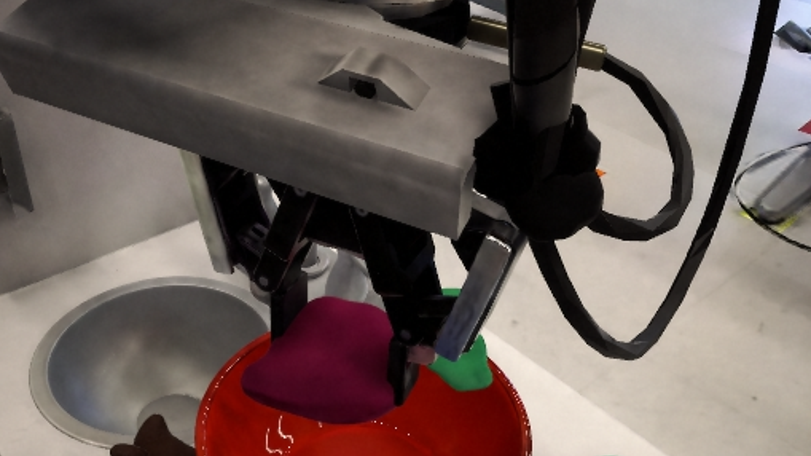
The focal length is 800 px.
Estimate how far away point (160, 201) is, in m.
0.627
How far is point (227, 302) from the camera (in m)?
0.585
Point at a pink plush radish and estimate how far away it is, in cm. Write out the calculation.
Pixel: (324, 354)
Endpoints: (319, 296), (319, 424)
Apparent size = 424 − 296 = 128 px
True size ≈ 5.7 cm
Distance from the camera = focal length × true size ÷ apparent size = 800 × 5.7 ÷ 128 = 35.6 cm
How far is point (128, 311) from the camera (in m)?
0.584
